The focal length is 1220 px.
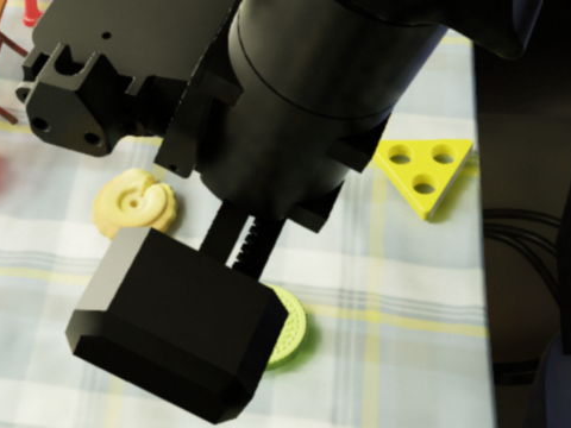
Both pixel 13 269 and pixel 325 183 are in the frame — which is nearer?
pixel 325 183

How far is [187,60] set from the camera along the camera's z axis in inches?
15.21

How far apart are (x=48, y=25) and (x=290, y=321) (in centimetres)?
20.7

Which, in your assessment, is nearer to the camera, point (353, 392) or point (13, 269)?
point (353, 392)

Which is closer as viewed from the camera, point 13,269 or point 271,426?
point 271,426

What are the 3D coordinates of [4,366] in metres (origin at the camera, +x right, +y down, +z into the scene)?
(-0.127, 0.069, 0.553)

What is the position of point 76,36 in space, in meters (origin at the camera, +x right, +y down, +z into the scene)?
(-0.067, -0.057, 0.393)

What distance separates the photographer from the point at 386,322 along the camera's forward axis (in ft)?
1.839

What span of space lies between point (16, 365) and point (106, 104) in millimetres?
215

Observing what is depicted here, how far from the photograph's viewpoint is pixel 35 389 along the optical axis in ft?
1.786

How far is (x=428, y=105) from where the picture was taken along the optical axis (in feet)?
2.101

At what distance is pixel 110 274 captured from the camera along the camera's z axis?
1.246ft

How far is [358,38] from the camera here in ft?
1.073

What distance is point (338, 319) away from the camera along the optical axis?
0.562 meters

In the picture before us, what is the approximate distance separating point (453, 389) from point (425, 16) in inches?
10.11

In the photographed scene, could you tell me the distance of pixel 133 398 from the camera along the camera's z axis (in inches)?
21.23

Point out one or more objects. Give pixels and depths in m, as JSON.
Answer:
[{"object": "yellow triangle", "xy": [412, 177], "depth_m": 0.601}, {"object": "small tart", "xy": [142, 205], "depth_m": 0.597}]

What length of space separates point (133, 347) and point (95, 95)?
0.078 meters
